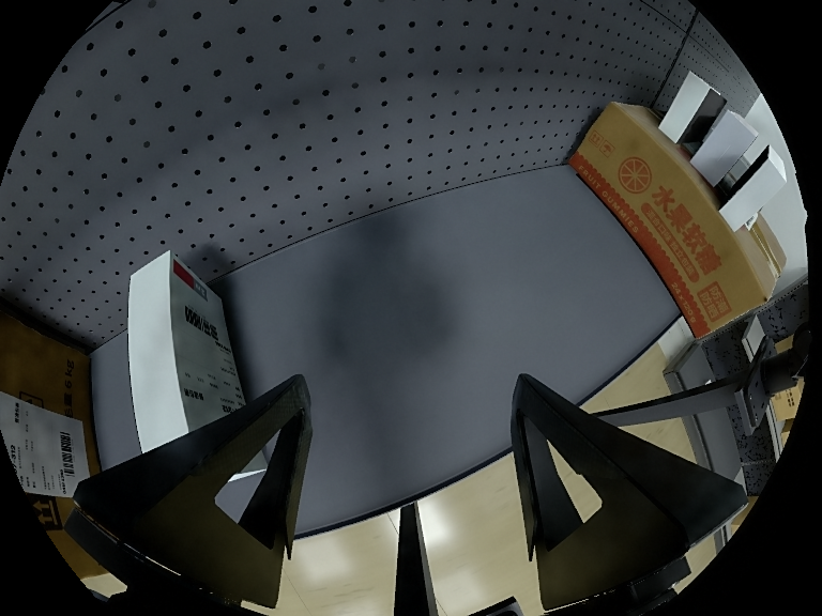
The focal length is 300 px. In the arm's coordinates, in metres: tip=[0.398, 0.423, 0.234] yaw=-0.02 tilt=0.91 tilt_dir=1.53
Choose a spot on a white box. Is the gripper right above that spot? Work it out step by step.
White box: at (730, 210)
Spot straight below the gripper: (407, 415)
Gap right in the picture ≈ 0.350 m
Gap up in the picture ≈ 0.155 m
Picture right, in the arm's axes = (cos(yaw), sin(yaw)) = (cos(-0.02), sin(-0.02)) = (1.000, -0.020)
Picture up, in the arm's axes = (-sin(yaw), cos(yaw)) = (0.020, 1.000)
Move = gap right × picture right + gap up × picture up = 0.350 × (1.000, -0.020) + 0.155 × (0.020, 1.000) = (0.353, 0.148) m
New position = tip + move = (0.398, 0.423) + (0.353, 0.148) = (0.751, 0.571) m
Distance to move = √(0.353² + 0.148²) = 0.383 m
Lined up (within 0.02 m)? 0.383 ≥ 0.02, so no
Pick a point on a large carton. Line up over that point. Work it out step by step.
Large carton: at (727, 273)
Spot straight below the gripper: (407, 415)
Gap right in the picture ≈ 0.365 m
Gap up in the picture ≈ 0.103 m
Picture right, in the arm's axes = (cos(yaw), sin(yaw)) = (cos(-0.02), sin(-0.02)) = (1.000, -0.020)
Picture up, in the arm's axes = (-sin(yaw), cos(yaw)) = (0.020, 1.000)
Move = gap right × picture right + gap up × picture up = 0.365 × (1.000, -0.020) + 0.103 × (0.020, 1.000) = (0.367, 0.096) m
New position = tip + move = (0.398, 0.423) + (0.367, 0.096) = (0.765, 0.519) m
Distance to move = √(0.367² + 0.096²) = 0.379 m
Lined up before moving (within 0.02 m)? 0.379 ≥ 0.02, so no
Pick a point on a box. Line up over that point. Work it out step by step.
Box: at (709, 167)
Spot straight below the gripper: (407, 415)
Gap right in the picture ≈ 0.362 m
Gap up in the picture ≈ 0.222 m
Picture right, in the arm's axes = (cos(yaw), sin(yaw)) = (cos(-0.02), sin(-0.02)) = (1.000, -0.020)
Picture up, in the arm's axes = (-sin(yaw), cos(yaw)) = (0.020, 1.000)
Move = gap right × picture right + gap up × picture up = 0.362 × (1.000, -0.020) + 0.222 × (0.020, 1.000) = (0.366, 0.215) m
New position = tip + move = (0.398, 0.423) + (0.366, 0.215) = (0.764, 0.638) m
Distance to move = √(0.366² + 0.215²) = 0.424 m
Lined up before moving (within 0.02 m)? 0.424 ≥ 0.02, so no
